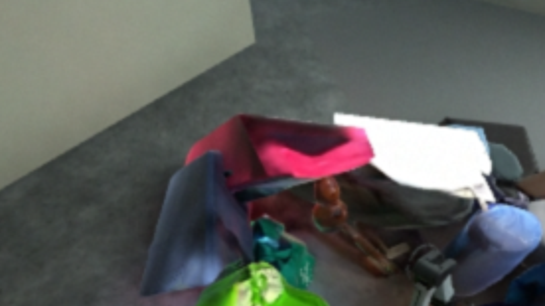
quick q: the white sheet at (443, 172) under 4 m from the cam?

yes

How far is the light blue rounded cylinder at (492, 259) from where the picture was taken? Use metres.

Depth: 2.01 m.

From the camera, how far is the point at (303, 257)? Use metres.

Around 2.39 m.

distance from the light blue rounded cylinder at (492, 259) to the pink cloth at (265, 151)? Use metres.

0.92 m or so.

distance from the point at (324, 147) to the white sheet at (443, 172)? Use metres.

I get 0.45 m.

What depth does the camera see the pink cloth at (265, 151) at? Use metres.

It's about 2.24 m away.

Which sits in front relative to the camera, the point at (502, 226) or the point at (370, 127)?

The point at (502, 226), it seems.

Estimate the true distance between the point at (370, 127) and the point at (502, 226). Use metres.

That's roughly 0.67 m.

